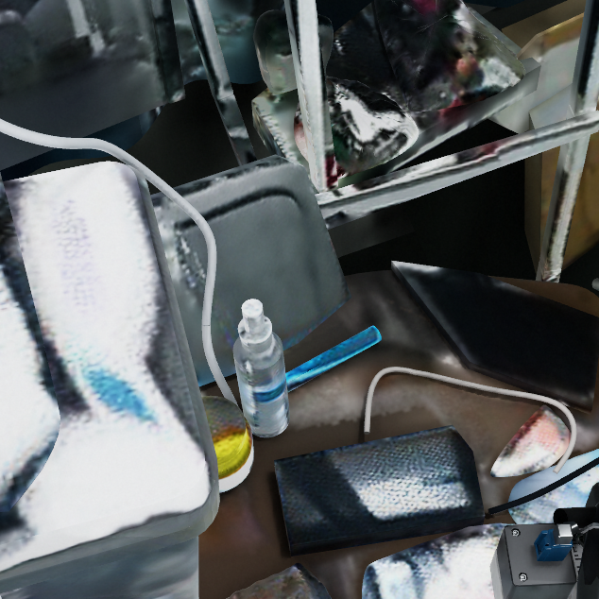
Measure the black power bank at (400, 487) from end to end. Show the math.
Physical size ≈ 12.2 cm
Endpoints: (282, 510), (476, 473)
Apparent size = √((476 - 282)² + (510 - 473)²) = 197 px
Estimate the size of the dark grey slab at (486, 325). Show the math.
Physical size ≈ 13.5 cm
Endpoints: (414, 298), (596, 366)
Apparent size = √((596 - 414)² + (366 - 298)²) = 194 px
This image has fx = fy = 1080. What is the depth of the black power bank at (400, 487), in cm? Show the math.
Distance = focal length · physical size / apparent size = 1080 · 12.2 / 197 = 66.9 cm
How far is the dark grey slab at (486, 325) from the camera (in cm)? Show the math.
Distance = focal length · physical size / apparent size = 1080 · 13.5 / 194 = 75.2 cm
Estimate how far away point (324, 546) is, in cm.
64.7
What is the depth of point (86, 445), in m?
0.467
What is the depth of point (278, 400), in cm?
67.2
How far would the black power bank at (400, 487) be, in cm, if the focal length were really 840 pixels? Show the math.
Distance = focal length · physical size / apparent size = 840 · 12.2 / 197 = 52.0 cm
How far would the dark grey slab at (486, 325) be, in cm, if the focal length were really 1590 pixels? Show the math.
Distance = focal length · physical size / apparent size = 1590 · 13.5 / 194 = 110.6 cm
